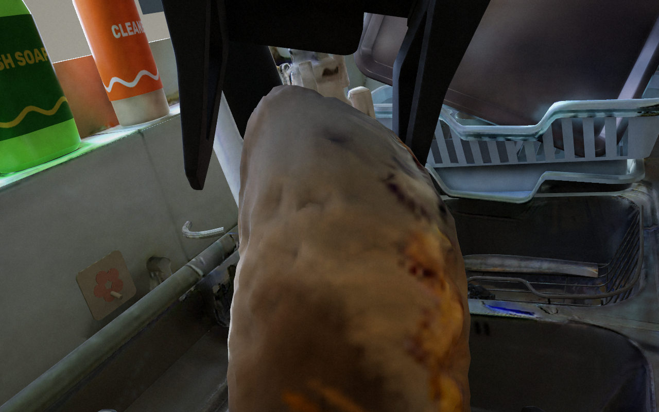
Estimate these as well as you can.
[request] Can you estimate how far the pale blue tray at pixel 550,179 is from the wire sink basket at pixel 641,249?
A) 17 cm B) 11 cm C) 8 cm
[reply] A
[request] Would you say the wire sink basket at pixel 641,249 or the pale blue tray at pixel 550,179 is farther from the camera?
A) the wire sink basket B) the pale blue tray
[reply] B
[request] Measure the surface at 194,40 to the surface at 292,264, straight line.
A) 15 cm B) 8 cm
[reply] B
